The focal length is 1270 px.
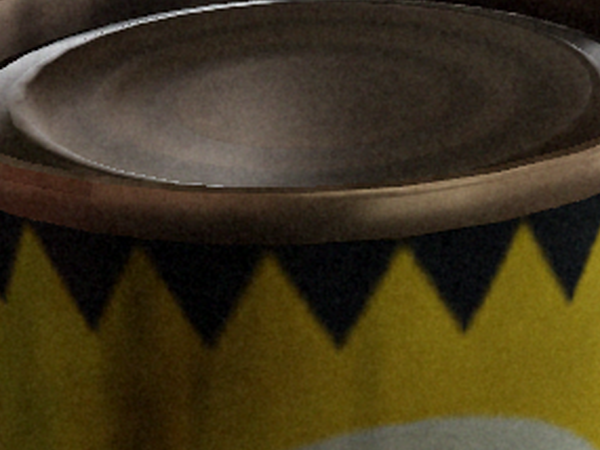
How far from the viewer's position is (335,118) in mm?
85

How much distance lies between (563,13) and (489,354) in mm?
41

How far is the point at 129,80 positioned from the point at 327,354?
0.033m

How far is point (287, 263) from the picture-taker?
64mm

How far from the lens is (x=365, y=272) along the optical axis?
65 millimetres

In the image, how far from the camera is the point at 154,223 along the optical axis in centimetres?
6.4

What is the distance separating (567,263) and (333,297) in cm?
1.3

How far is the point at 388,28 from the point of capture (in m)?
0.100

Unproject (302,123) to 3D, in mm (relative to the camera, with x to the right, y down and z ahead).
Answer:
(0, -7, 84)

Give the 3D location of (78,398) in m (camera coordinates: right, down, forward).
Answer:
(-0.012, 0.010, 0.072)

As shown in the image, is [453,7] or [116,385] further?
[453,7]

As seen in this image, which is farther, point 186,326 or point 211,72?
point 211,72

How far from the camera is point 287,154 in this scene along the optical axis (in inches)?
3.09

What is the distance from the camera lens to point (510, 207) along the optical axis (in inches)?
2.53

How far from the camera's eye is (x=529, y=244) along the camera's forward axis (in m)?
0.067

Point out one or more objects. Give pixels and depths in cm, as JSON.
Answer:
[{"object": "yellow can", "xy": [422, 400], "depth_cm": 6.9}]
